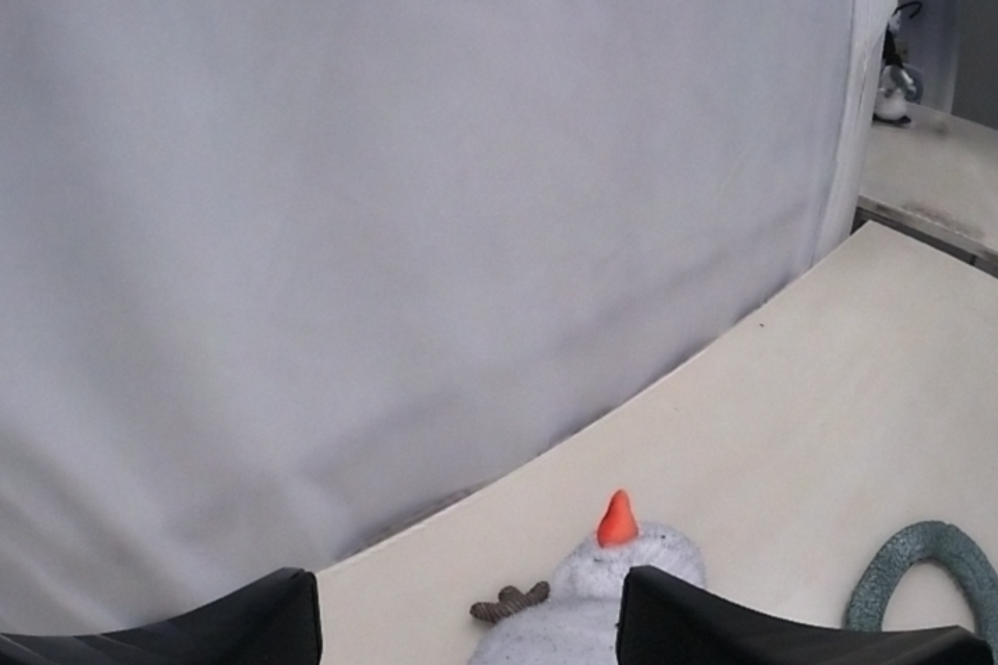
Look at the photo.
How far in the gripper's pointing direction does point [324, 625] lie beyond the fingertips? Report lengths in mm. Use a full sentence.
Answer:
The approach depth from the fingertips to point [324, 625] is about 259mm.
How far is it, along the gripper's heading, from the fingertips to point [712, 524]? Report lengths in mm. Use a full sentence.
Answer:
The gripper's remaining advance to be level with point [712, 524] is 291mm.
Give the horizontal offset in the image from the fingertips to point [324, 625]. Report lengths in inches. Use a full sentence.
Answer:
To be in line with point [324, 625], the fingertips should slide 4.1in to the left.
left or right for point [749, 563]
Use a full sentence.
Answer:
Horizontally, point [749, 563] is offset from the gripper to the right.
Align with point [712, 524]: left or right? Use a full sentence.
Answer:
From the hand's current position, point [712, 524] is to the right.
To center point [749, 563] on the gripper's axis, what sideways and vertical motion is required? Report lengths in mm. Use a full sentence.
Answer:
In the tool frame, pointing the fingers straight at point [749, 563] calls for a shift of 221mm to the right and 135mm down.
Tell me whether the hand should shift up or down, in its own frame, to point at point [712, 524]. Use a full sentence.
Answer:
In the gripper frame, the vertical direction toward point [712, 524] is down.
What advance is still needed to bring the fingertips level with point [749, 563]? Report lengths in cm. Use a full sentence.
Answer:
The approach depth from the fingertips to point [749, 563] is about 25.4cm.
